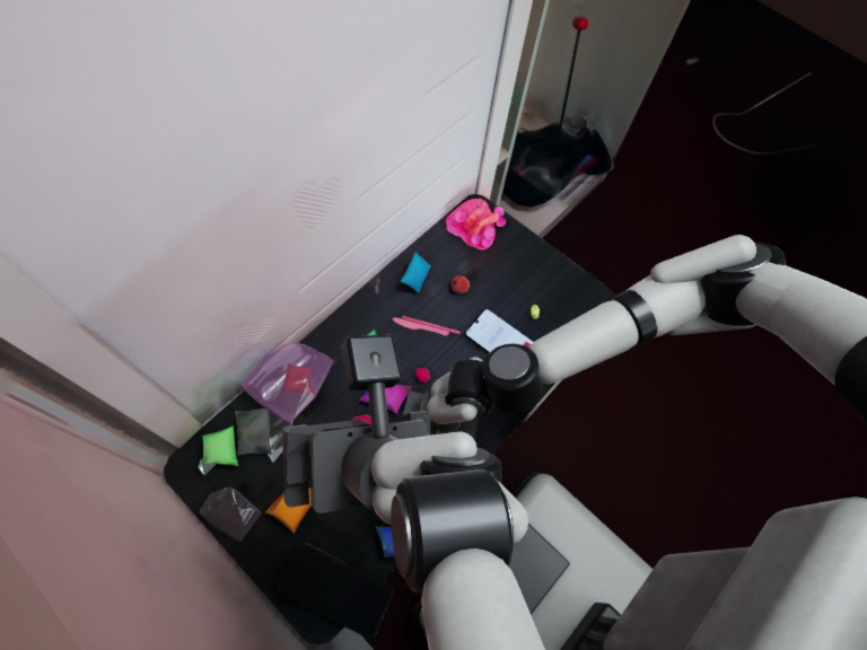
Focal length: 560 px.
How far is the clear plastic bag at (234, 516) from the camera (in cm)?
81.9
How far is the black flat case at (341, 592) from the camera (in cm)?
81.2
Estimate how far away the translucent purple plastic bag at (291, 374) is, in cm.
90.9
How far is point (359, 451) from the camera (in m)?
0.44
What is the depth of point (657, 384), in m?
1.73
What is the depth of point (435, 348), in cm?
99.0
